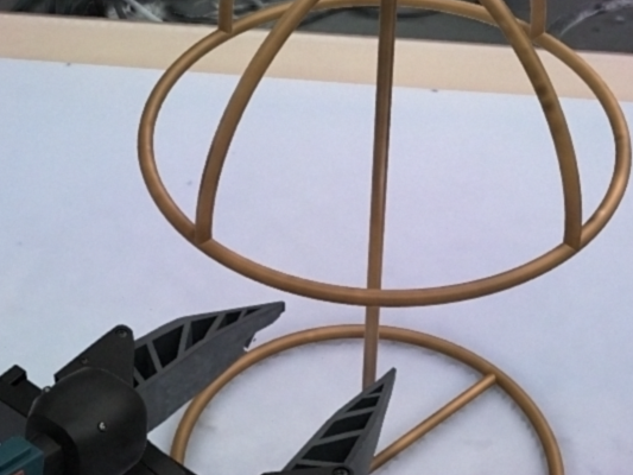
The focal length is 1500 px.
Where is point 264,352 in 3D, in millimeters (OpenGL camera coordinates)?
(-23, -51, -662)

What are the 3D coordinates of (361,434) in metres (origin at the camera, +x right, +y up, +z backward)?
(0.015, -0.065, -0.493)

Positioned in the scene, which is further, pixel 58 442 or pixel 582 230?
pixel 582 230

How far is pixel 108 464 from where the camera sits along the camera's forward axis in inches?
16.63

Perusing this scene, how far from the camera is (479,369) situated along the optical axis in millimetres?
659

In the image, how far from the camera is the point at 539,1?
529mm

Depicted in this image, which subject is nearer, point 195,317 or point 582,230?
point 582,230

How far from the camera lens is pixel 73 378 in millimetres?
429

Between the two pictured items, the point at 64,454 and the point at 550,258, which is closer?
the point at 64,454

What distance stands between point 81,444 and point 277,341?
256 mm

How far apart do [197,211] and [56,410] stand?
0.075m

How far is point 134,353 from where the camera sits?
0.520 metres

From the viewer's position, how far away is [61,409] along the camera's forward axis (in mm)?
419

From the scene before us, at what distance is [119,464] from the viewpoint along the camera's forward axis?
42.6 cm

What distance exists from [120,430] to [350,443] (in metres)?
0.100

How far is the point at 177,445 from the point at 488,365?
0.141m

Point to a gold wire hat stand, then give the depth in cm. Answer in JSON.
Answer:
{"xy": [571, 245], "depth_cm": 45.7}

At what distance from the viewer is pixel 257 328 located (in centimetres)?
54.4
